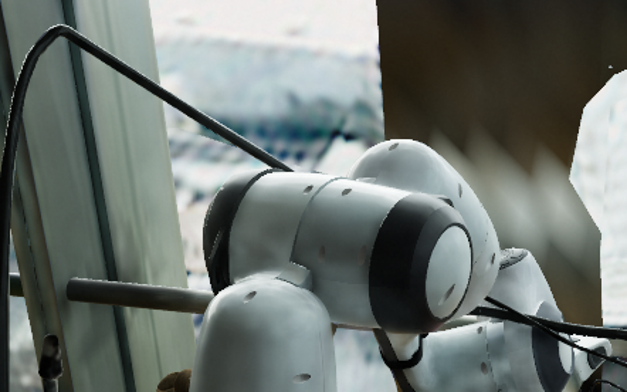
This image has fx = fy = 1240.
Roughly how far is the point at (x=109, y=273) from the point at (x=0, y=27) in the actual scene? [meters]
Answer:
Looks like 0.53 m.
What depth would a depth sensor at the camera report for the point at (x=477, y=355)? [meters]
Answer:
Roughly 1.25 m from the viewpoint.
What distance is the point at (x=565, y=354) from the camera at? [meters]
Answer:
Approximately 1.26 m.
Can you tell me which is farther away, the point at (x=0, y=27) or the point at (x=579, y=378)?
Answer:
It's the point at (x=0, y=27).
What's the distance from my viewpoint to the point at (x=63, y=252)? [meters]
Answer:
Approximately 2.02 m.
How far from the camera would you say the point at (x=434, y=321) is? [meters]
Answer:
Roughly 0.90 m from the viewpoint.
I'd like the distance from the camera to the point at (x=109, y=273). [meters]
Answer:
Roughly 2.18 m from the viewpoint.
